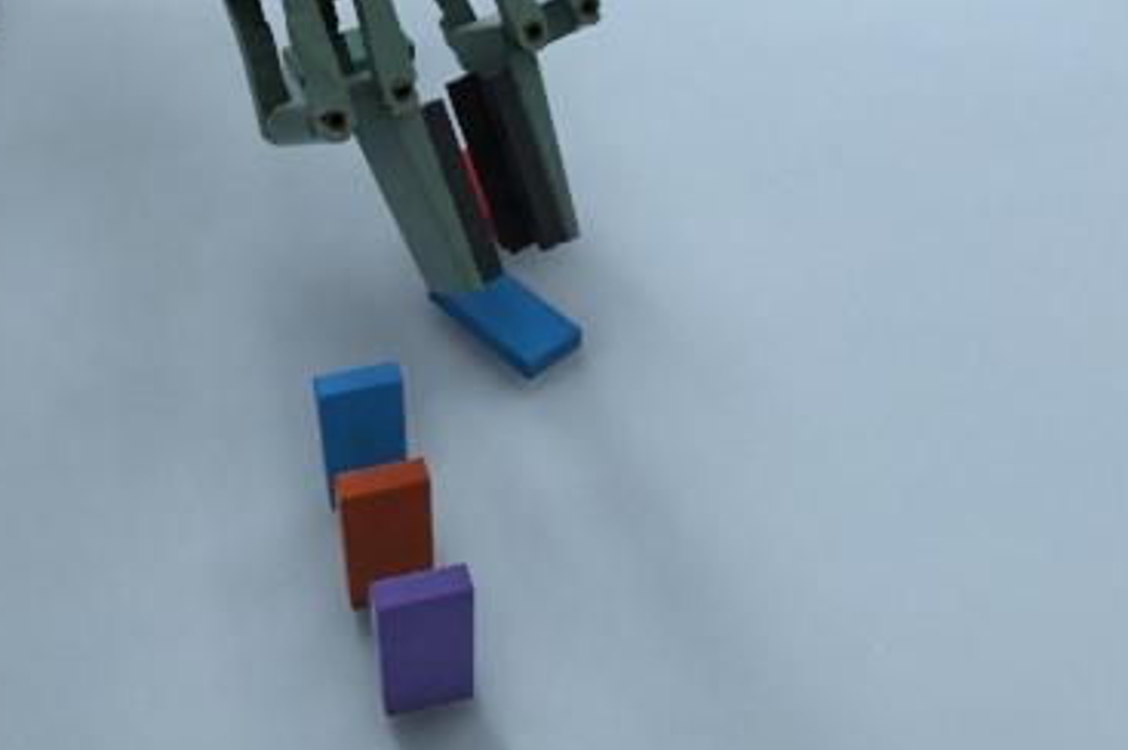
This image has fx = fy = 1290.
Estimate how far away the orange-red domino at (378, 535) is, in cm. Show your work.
True span ≈ 2.1 cm
Edge pixels: (341, 540), (433, 528)
Span in pixels = √((433 - 341)² + (540 - 528)²) = 93 px
Distance from the camera = focal length × true span / span in pixels = 1290 × 2.1 / 93 = 29.1 cm
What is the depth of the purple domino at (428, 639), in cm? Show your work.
True span ≈ 2.1 cm
Edge pixels: (375, 644), (473, 635)
Span in pixels = √((473 - 375)² + (644 - 635)²) = 98 px
Distance from the camera = focal length × true span / span in pixels = 1290 × 2.1 / 98 = 27.6 cm
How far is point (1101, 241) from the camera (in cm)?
39.0
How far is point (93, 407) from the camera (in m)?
0.359
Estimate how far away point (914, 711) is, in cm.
28.6
